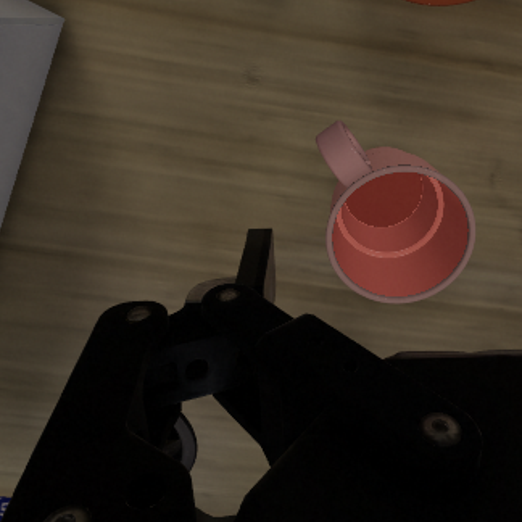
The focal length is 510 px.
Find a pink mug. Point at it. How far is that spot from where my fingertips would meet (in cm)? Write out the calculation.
Where the fingertips would meet: at (403, 237), depth ≈ 17.2 cm
Pink mug: at (403, 208), depth ≈ 27.3 cm
Ahead = object depth − fingertip depth = 27.3 − 17.2 = 10.1 cm
Right of the fingertips ≈ 1.5 cm
Down from the fingertips ≈ -1.2 cm
Total distance = √(ahead² + right² + down²) = √(10.1² + 1.5² + (-1.2)²) = 10.3 cm
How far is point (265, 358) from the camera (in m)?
0.09
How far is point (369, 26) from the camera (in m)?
0.24
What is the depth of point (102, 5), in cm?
23.6
